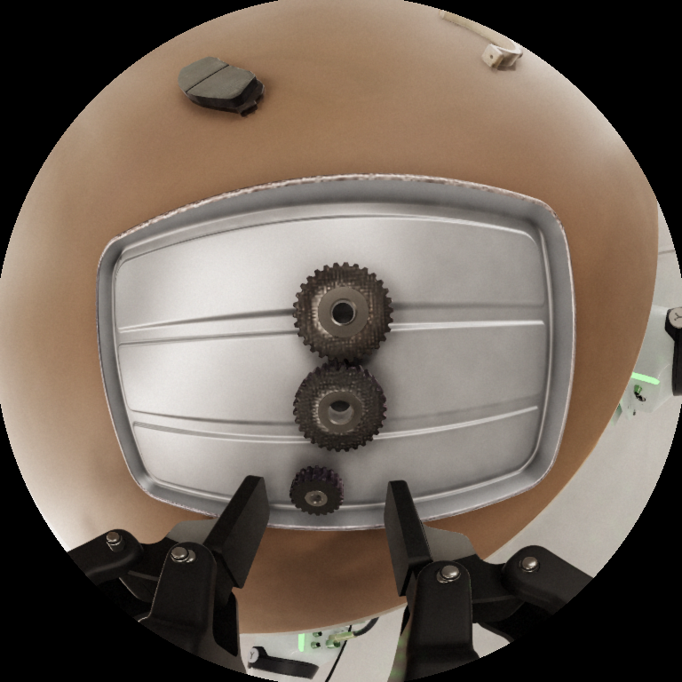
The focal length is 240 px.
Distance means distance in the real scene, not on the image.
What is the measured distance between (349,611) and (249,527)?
189 mm

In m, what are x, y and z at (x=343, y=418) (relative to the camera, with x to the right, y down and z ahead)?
(0.001, 0.027, 0.081)

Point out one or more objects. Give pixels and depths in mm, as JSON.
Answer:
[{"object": "small black gear", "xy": [314, 484], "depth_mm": 81}]

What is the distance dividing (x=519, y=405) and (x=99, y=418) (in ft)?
0.811

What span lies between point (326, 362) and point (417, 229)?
0.205 feet

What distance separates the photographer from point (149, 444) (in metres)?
0.090

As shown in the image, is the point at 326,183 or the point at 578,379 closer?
the point at 326,183

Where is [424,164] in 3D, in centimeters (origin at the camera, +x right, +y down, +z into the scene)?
(3.8, -8.1, 8.4)

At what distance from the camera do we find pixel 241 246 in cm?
8.3

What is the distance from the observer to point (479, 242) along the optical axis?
0.273 ft

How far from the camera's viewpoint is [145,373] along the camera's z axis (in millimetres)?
87

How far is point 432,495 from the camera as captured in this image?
0.094 meters

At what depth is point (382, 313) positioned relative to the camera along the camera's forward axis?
7.5cm

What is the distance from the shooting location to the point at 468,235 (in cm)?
8.3

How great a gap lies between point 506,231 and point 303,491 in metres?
0.143

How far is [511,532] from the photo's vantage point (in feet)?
0.337

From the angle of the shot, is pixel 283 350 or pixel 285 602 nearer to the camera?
pixel 283 350
